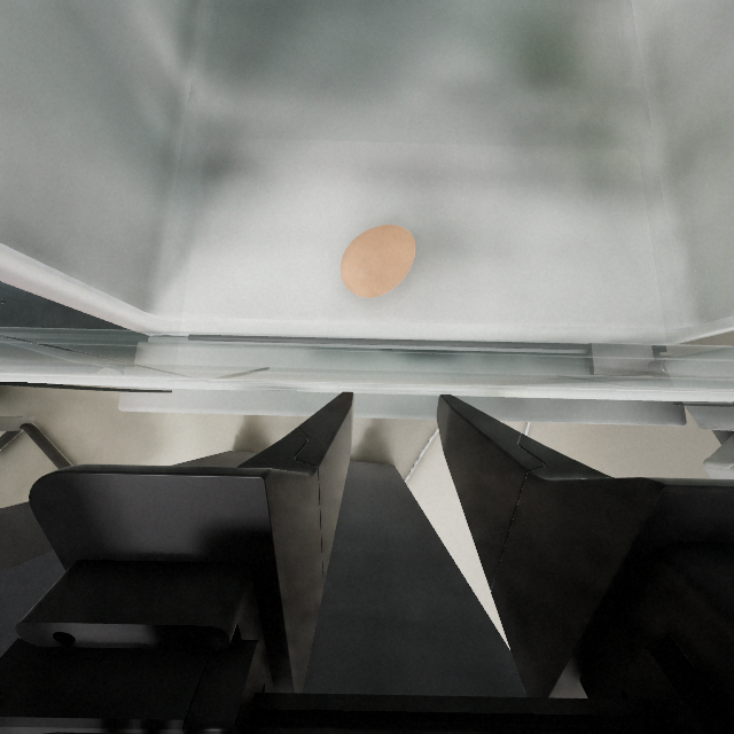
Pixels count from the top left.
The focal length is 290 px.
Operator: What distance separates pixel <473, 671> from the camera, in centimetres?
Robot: approximately 16.5 centimetres
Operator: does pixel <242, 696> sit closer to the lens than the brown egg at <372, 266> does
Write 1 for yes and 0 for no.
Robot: 1
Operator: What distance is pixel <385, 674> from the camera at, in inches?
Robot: approximately 6.2 inches
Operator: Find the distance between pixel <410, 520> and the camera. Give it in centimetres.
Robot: approximately 40.8 centimetres
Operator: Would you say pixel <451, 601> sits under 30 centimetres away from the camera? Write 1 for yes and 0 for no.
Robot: 1
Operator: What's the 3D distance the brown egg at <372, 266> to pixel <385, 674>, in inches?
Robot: approximately 9.1 inches
